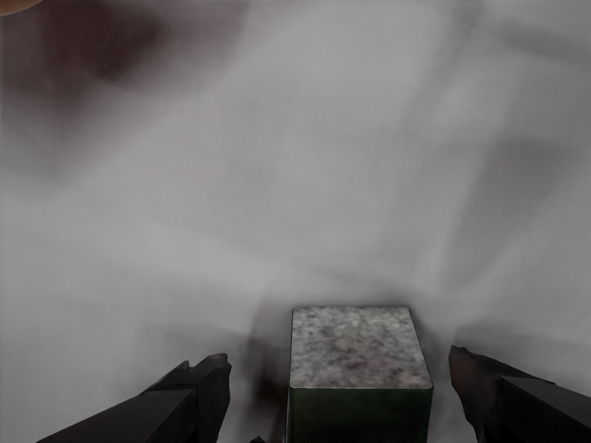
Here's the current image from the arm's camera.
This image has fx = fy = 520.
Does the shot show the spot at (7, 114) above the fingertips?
yes
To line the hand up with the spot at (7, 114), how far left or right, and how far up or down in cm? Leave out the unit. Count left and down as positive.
[9.1, -6.4]
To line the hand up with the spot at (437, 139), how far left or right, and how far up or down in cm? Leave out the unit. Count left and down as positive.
[-2.7, -5.8]
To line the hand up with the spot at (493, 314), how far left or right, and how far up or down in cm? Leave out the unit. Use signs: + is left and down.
[-5.0, -0.2]
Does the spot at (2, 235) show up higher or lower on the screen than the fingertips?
higher
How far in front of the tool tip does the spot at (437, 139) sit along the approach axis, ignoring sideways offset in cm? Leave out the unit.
1.8
